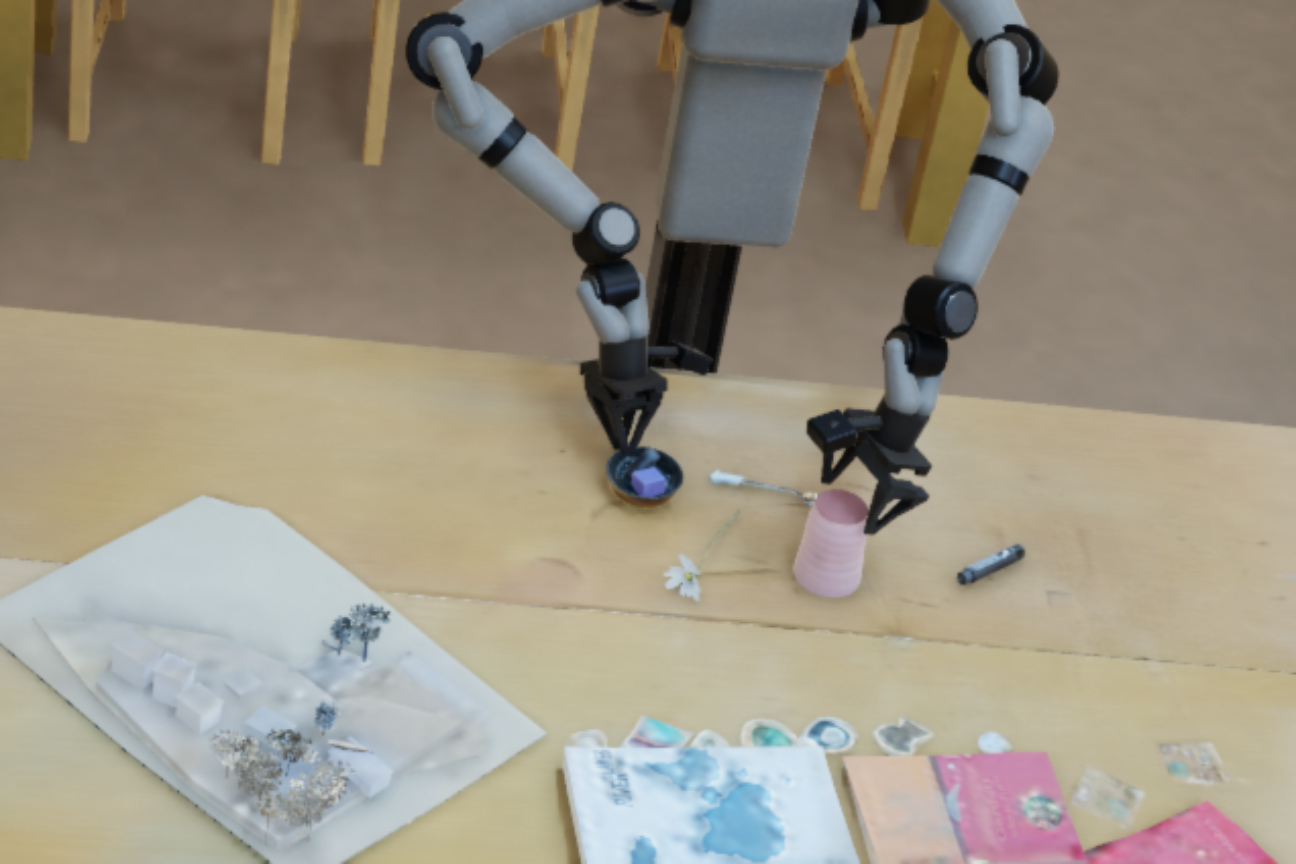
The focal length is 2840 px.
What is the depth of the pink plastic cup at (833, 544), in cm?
326.5
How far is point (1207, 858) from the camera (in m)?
2.96
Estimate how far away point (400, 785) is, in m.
2.91
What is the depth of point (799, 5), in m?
3.31
